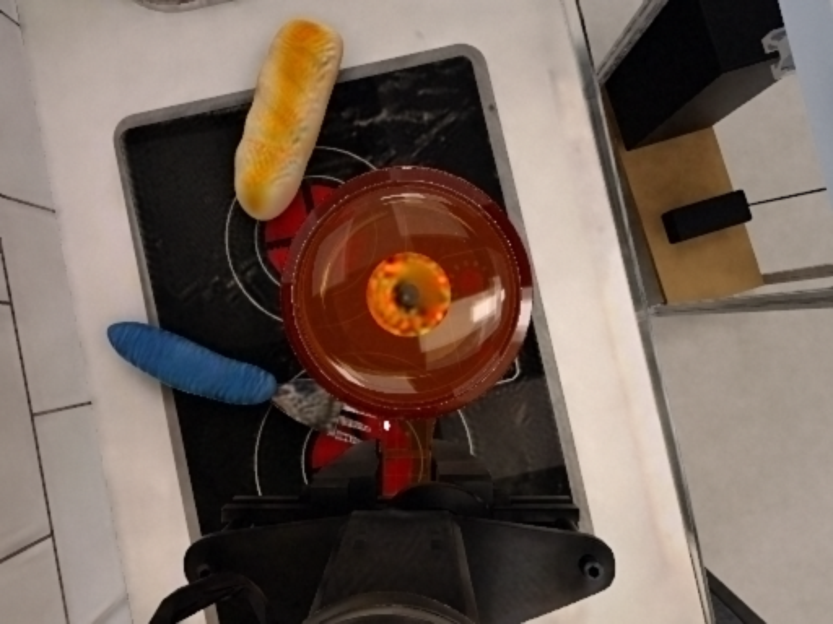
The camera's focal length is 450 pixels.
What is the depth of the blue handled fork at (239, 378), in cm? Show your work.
Physical size: about 1.9 cm
Endpoints: (231, 402), (245, 362)
Apparent size = sqrt((245 - 231)^2 + (402 - 362)^2) = 42 px
Depth = focal length * physical size / apparent size = 450 * 1.9 / 42 = 20.4 cm
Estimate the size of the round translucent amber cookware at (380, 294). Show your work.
Physical size: about 8.5 cm
Endpoints: (279, 294), (533, 294)
Apparent size = 533 - 279 = 254 px
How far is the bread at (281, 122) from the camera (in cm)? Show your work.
Physical size: about 9.6 cm
Endpoints: (252, 217), (314, 21)
Apparent size = sqrt((314 - 252)^2 + (217 - 21)^2) = 206 px
Depth = focal length * physical size / apparent size = 450 * 9.6 / 206 = 21.0 cm
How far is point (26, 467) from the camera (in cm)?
18.3
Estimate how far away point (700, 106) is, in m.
0.689
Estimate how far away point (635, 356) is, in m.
0.225
